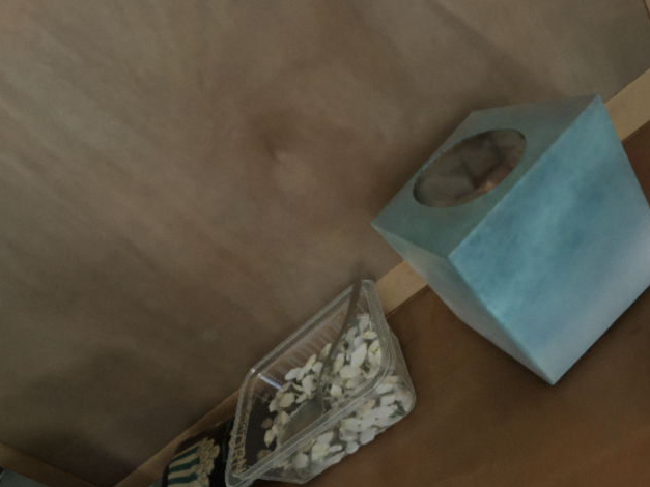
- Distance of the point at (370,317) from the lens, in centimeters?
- roughly 36.7 cm
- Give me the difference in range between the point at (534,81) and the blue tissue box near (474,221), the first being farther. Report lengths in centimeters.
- roughly 13.1 cm
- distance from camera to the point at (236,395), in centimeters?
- roughly 47.3 cm
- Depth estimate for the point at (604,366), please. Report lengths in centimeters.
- roughly 21.3 cm
